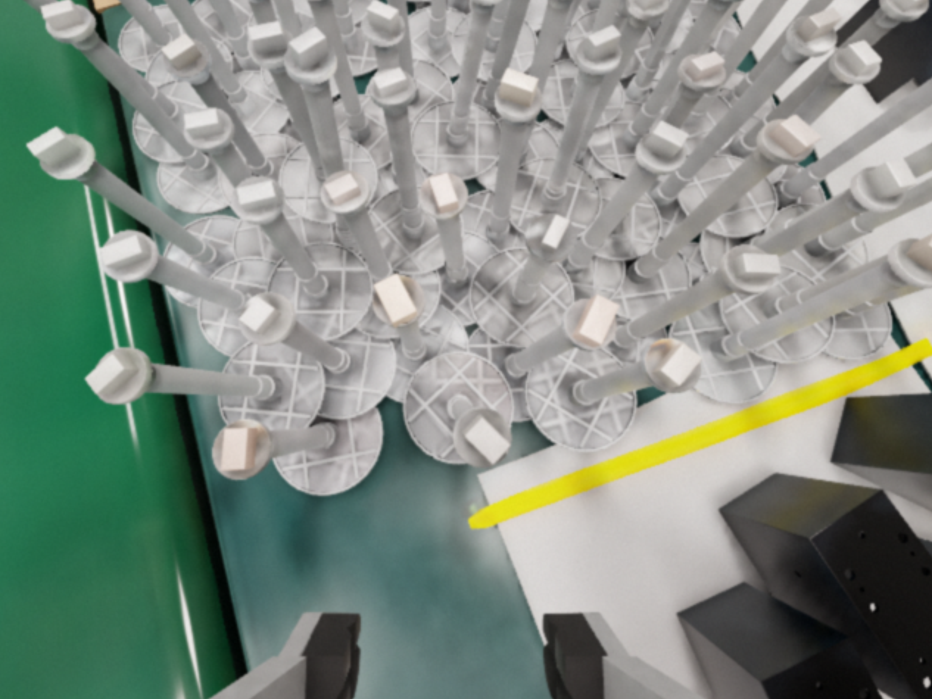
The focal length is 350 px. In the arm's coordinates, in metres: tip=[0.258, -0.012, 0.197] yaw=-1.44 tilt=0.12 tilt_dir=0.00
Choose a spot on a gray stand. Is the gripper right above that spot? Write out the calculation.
Gray stand: pixel (477, 402)
Going straight down, the gripper lands at: (438, 487)
Gap right in the picture ~ 0.035 m
Gap up in the picture ~ 0.071 m
Picture right, in the arm's axes = (cos(yaw), sin(yaw)) = (cos(-1.44), sin(-1.44)) = (0.130, -0.991)
Picture up, in the arm's axes = (-sin(yaw), cos(yaw)) = (0.991, 0.130)
Move = gap right * picture right + gap up * picture up = 0.035 * (0.130, -0.991) + 0.071 * (0.991, 0.130) = (0.075, -0.025) m
New position = tip + move = (0.258, -0.012) + (0.075, -0.025) = (0.333, -0.037) m
Distance to move = sqrt(0.075**2 + (-0.025)**2) = 0.079 m
Lined up (within 0.02 m)? 0.079 >= 0.02, so no
